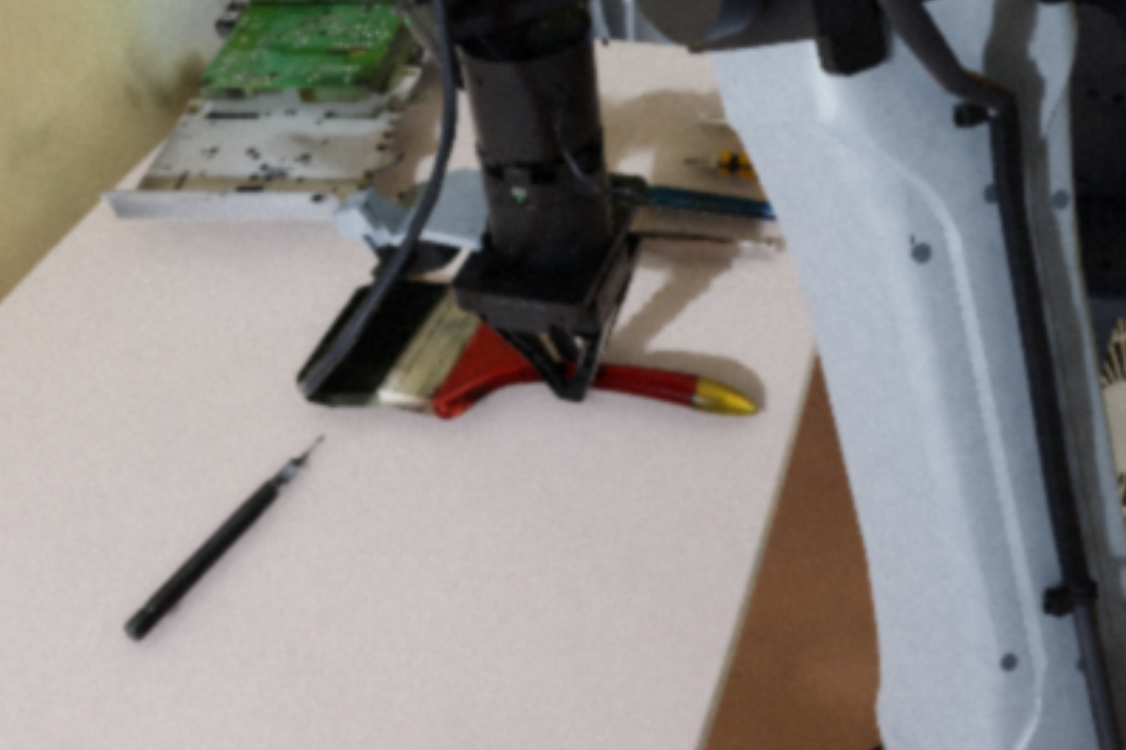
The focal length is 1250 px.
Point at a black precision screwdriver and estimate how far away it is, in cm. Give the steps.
Location: (151, 612)
Opposite edges: (129, 636), (323, 435)
Span in pixels = √((323 - 129)² + (636 - 435)²) = 279 px
Actual span ≈ 14.0 cm
Distance from the camera = focal length × actual span / span in pixels = 1250 × 14.0 / 279 = 62.7 cm
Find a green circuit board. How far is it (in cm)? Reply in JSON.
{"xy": [332, 58], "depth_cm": 83.6}
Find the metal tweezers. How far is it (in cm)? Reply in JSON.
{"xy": [691, 250], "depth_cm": 72.1}
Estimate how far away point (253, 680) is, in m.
0.551
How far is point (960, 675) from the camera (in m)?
0.286
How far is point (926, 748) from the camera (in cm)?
30.6
